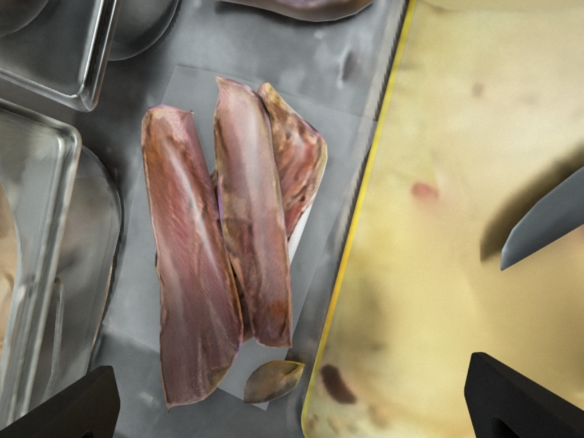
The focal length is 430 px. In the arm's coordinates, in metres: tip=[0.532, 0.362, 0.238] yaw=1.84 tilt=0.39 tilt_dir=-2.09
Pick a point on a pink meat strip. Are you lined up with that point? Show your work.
Pink meat strip: pixel (200, 325)
Where the gripper would land: (359, 253)
Error right in the image ≈ -0.086 m
Error up in the image ≈ -0.041 m
Image right, in the arm's axes = (cos(yaw), sin(yaw)) = (cos(1.84), sin(1.84)) = (-0.266, 0.964)
Image up, in the arm's axes = (-sin(yaw), cos(yaw)) = (-0.964, -0.266)
Move = error right · image right + error up · image up = -0.086 · (-0.266, 0.964) + (-0.041) · (-0.964, -0.266) = (0.062, -0.072) m
Target = tip + move = (0.532, 0.362) + (0.062, -0.072) = (0.594, 0.290) m
Distance to move = √(0.062² + (-0.072)²) = 0.095 m
Lined up (within 0.02 m)? 0.095 ≥ 0.02, so no
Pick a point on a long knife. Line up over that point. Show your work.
Long knife: pixel (556, 216)
Where the gripper would land: (359, 253)
Error right in the image ≈ 0.090 m
Error up in the image ≈ 0.028 m
Image right, in the arm's axes = (cos(yaw), sin(yaw)) = (cos(1.84), sin(1.84)) = (-0.266, 0.964)
Image up, in the arm's axes = (-sin(yaw), cos(yaw)) = (-0.964, -0.266)
Move = error right · image right + error up · image up = 0.090 · (-0.266, 0.964) + 0.028 · (-0.964, -0.266) = (-0.051, 0.079) m
Target = tip + move = (0.532, 0.362) + (-0.051, 0.079) = (0.481, 0.441) m
Distance to move = √((-0.051)² + 0.079²) = 0.094 m
Lined up already (within 0.02 m)? 0.094 ≥ 0.02, so no
